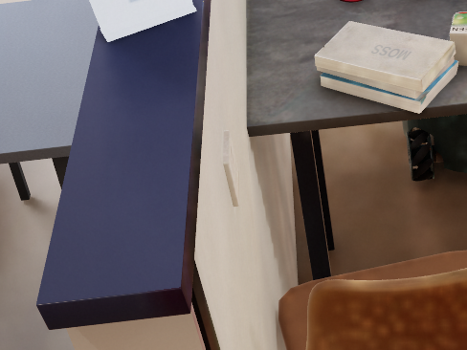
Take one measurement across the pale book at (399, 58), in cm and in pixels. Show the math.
Actual size ≈ 23.6 cm
Edges: (326, 44), (443, 67)
Size in the image = √((443 - 326)² + (67 - 44)²) = 119 px
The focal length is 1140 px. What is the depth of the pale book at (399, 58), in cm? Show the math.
Depth = focal length · actual size / size in the image = 1140 · 23.6 / 119 = 226.1 cm
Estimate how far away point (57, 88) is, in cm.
231.9
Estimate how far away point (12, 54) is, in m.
2.444
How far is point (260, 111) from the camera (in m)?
2.185
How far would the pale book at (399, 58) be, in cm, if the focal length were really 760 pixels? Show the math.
Depth = focal length · actual size / size in the image = 760 · 23.6 / 119 = 150.7 cm
